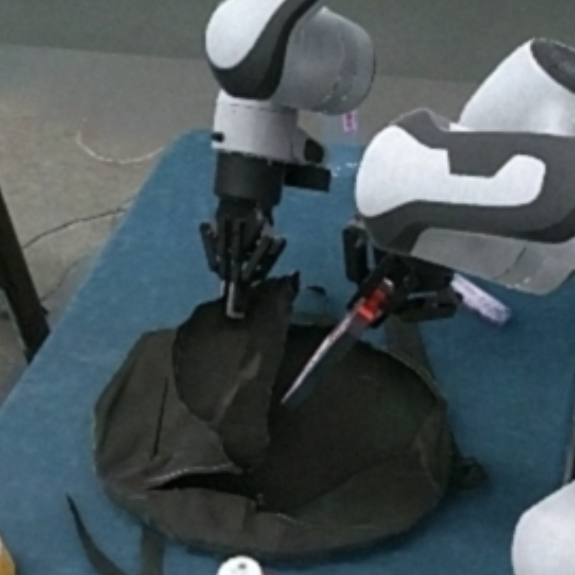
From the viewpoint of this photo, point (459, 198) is 66.7 cm away.
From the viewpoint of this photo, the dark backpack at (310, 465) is 126.7 cm away.
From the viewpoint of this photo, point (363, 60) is 110.1 cm away.
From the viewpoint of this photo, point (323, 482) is 124.5 cm away.
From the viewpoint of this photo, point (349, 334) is 100.4 cm away.
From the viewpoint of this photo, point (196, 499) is 119.5 cm away.
